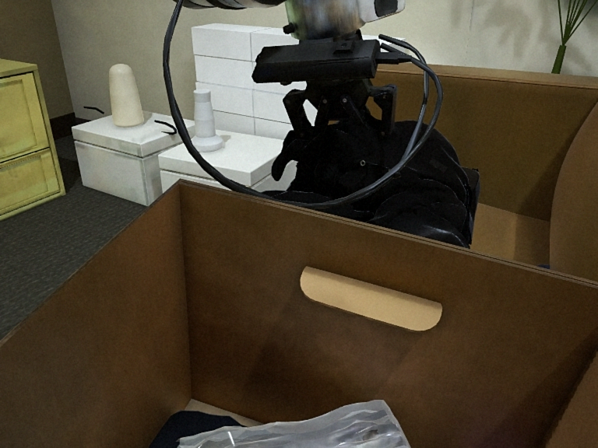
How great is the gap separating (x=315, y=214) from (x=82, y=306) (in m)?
0.16

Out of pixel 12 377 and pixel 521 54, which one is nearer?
pixel 12 377

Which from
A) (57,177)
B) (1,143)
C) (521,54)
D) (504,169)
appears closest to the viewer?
(504,169)

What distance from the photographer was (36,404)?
31.0cm

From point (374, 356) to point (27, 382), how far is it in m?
0.25

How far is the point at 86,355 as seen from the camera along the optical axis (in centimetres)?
34.7

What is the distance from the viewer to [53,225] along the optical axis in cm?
199.7

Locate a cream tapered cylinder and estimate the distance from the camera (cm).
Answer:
[121, 115], 216.9 cm

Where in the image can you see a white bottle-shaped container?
[205,116]

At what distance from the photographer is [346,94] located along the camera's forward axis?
65.1cm

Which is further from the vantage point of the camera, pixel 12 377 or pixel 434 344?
pixel 434 344

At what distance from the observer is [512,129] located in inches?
43.18

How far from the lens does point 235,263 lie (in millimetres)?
427

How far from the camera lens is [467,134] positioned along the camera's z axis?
1140 millimetres

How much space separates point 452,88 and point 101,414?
950mm

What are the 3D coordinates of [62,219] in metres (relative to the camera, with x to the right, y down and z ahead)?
(-0.882, -0.016, 2.042)

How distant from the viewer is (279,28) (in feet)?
6.77

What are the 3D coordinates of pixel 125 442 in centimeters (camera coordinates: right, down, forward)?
(-13.7, 17.3, 43.2)

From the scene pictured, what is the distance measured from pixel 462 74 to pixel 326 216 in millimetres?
840
